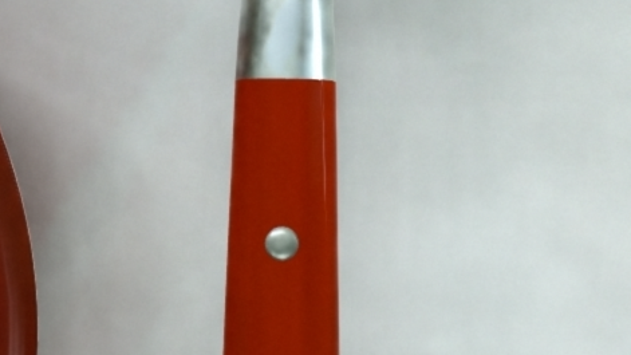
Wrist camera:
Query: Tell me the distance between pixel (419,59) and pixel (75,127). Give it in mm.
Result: 67 millimetres
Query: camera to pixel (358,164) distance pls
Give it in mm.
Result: 211 millimetres
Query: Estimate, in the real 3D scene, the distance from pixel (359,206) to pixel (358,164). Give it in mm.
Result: 8 millimetres
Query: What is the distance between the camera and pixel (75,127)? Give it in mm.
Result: 208 millimetres
